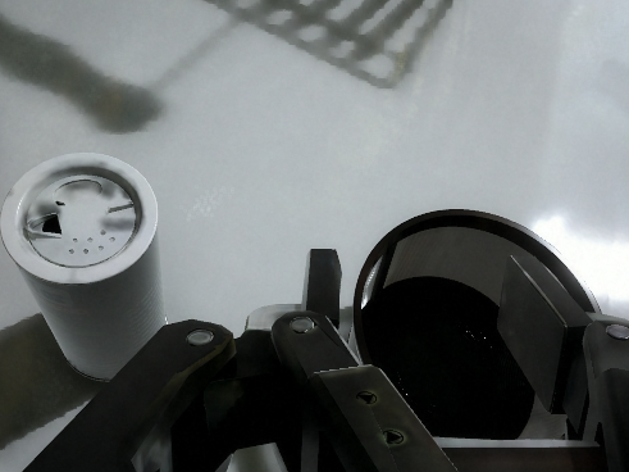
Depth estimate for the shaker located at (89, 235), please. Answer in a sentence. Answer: The shaker located at (89, 235) sits 0.174 m from the camera.
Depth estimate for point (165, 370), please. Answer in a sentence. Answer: Point (165, 370) sits 0.106 m from the camera.
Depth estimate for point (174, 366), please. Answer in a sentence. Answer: Point (174, 366) sits 0.106 m from the camera.
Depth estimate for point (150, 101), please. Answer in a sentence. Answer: Point (150, 101) sits 0.302 m from the camera.
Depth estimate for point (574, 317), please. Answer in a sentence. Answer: Point (574, 317) sits 0.134 m from the camera.
